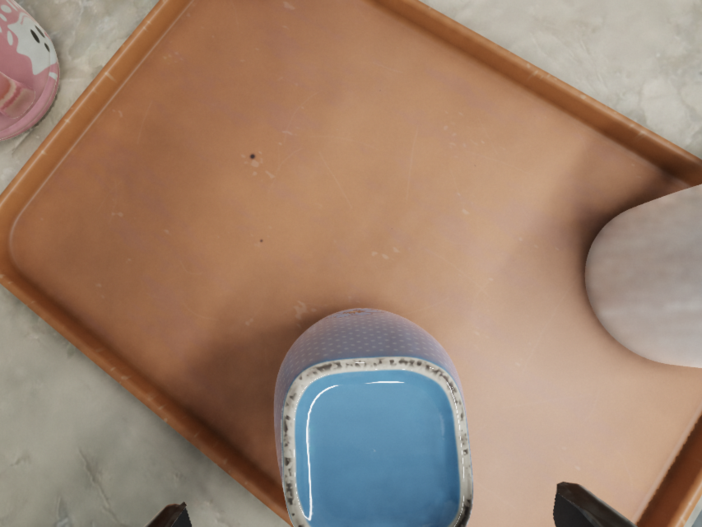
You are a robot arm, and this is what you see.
1. I'd like the distance from the camera to the blue mug @ (405, 440). Measure in m. Number only.
0.107
2. I'd like the distance from the camera to the spot at pixel (355, 283). Measure in m. Number only.
0.217
3. I'd like the distance from the camera to the spot at pixel (361, 500). Measure in m. Number only.
0.104
4. I'd like the distance from the camera to the spot at pixel (522, 288). Measure in m. Number only.
0.216
5. I'd like the distance from the camera to the spot at pixel (411, 25). Measure in m. Number only.
0.240
6. I'd like the distance from the camera to the spot at pixel (135, 90). Measure in m. Number only.
0.235
7. Tell me if the spot at pixel (434, 362) is farther away than the spot at pixel (125, 152).
Nope
